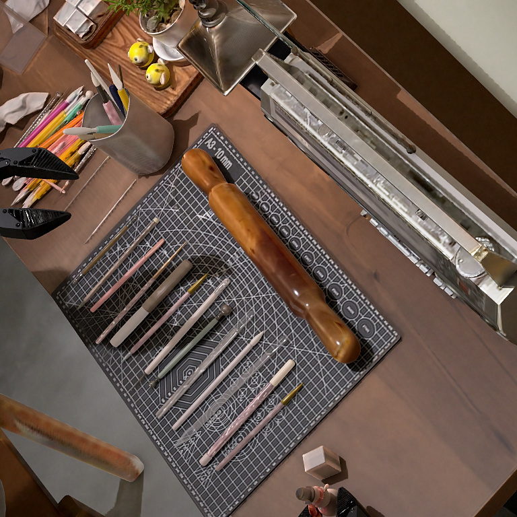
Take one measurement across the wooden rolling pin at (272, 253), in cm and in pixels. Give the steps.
Physical size ~ 4.2 cm
Endpoints: (256, 267), (284, 244)
Apparent size = sqrt((284 - 256)**2 + (267 - 244)**2) = 36 px
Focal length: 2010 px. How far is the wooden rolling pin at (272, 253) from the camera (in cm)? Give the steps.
Distance from the camera = focal length * physical size / apparent size = 2010 * 4.2 / 36 = 234.5 cm
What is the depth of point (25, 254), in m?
2.607
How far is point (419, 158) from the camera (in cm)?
209.5
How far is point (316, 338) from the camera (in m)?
2.265
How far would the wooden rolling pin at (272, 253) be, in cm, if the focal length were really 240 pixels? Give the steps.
Distance from the camera = focal length * physical size / apparent size = 240 * 4.2 / 36 = 28.0 cm
